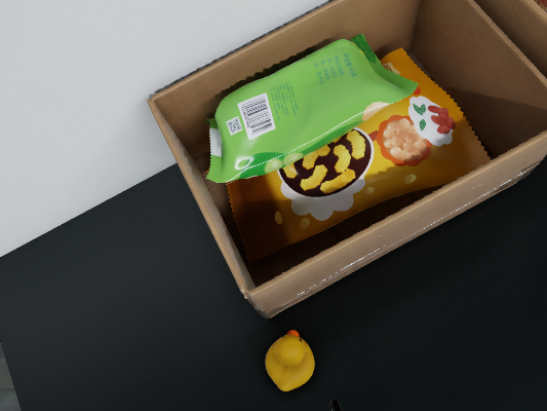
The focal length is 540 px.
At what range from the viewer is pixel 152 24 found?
42.6cm

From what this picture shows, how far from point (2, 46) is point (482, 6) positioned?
413 mm

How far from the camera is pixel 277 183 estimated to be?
537 mm

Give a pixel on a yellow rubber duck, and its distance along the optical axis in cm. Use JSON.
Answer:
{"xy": [294, 360], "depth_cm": 50.6}

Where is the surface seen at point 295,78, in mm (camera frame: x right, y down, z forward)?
(20, -120, 500)

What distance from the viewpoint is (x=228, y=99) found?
49.5 cm

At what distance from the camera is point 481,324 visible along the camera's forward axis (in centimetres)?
53.3

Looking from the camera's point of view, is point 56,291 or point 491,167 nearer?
point 491,167

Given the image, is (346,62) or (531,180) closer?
(346,62)

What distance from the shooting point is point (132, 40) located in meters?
0.431

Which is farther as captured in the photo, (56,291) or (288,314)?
(56,291)

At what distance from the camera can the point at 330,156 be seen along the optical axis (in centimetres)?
51.1

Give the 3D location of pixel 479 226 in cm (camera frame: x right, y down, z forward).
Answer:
(21.4, 2.1, 56.4)

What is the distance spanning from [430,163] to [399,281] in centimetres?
12.9

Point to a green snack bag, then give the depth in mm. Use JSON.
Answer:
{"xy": [288, 111], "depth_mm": 497}

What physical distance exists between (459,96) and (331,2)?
18.5cm

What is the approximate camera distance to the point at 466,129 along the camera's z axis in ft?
1.688

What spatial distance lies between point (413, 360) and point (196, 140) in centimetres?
31.5

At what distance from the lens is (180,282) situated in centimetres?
58.0
